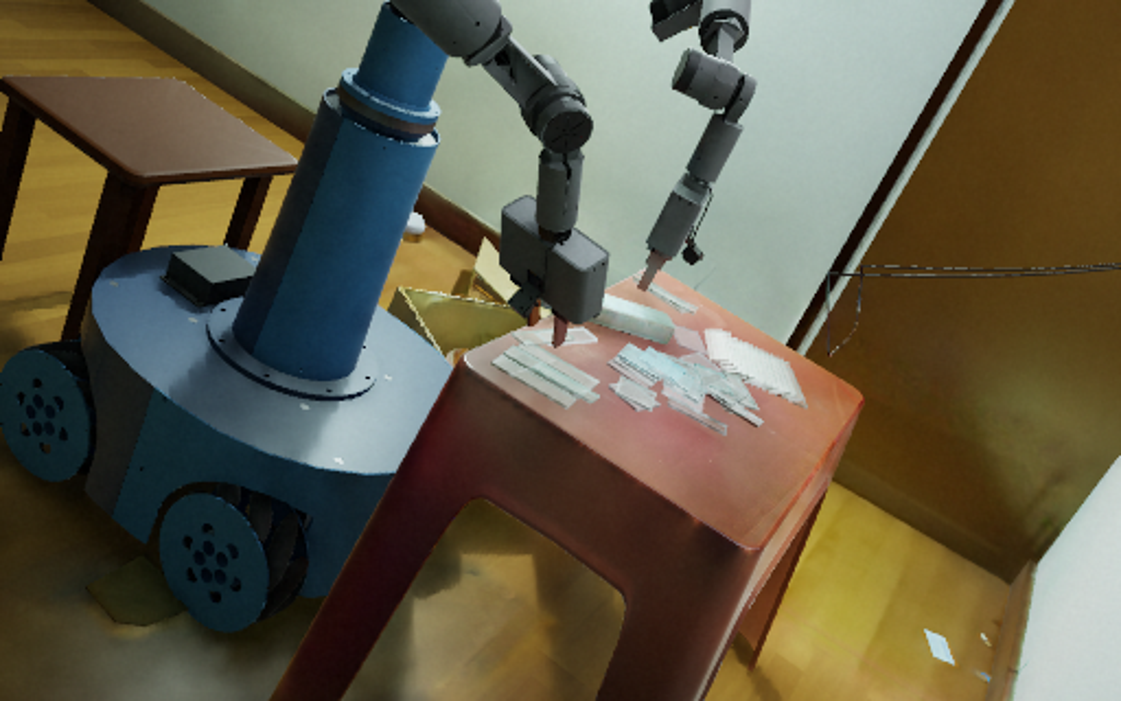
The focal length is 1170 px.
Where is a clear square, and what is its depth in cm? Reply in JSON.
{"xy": [622, 386], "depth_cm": 139.3}
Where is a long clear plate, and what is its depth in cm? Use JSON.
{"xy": [533, 351], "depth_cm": 138.1}
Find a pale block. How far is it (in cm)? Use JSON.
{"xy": [618, 316], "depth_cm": 154.3}
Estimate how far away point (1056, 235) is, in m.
2.423
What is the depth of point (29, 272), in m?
2.073
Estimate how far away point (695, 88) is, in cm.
154.4
